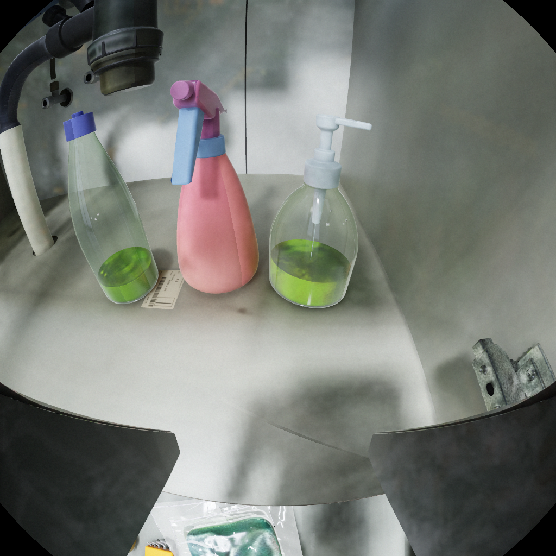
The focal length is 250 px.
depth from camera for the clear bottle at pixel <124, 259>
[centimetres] The clear bottle at pixel <124, 259> appears at a camera distance of 20.0 cm.
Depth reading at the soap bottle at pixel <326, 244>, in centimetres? From the lens, the soap bottle at pixel <326, 244> is about 19.0 cm away.
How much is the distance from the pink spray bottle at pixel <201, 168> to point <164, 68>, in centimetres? Point <164, 68> lies at a distance from the pink spray bottle at pixel <201, 168> of about 41.9 cm.
